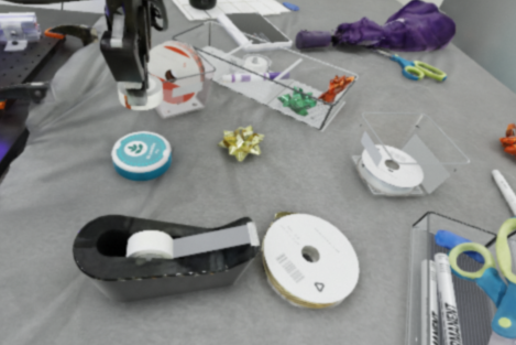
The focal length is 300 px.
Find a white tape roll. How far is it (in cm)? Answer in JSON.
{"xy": [154, 89], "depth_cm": 36.1}
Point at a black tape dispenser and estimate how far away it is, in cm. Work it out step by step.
Position in the image: (119, 280)
Opposite edges: (73, 259), (253, 259)
Size in pixels = 253 - 73 = 180 px
True size ~ 15.1 cm
Distance from the camera = focal length * true size / size in pixels = 300 * 15.1 / 180 = 25.2 cm
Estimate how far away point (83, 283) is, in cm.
30.0
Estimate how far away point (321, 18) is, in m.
0.894
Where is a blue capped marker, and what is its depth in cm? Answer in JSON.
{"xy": [450, 315], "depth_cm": 28.6}
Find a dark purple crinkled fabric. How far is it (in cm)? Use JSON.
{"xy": [401, 28], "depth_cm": 73.8}
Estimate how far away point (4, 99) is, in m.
0.458
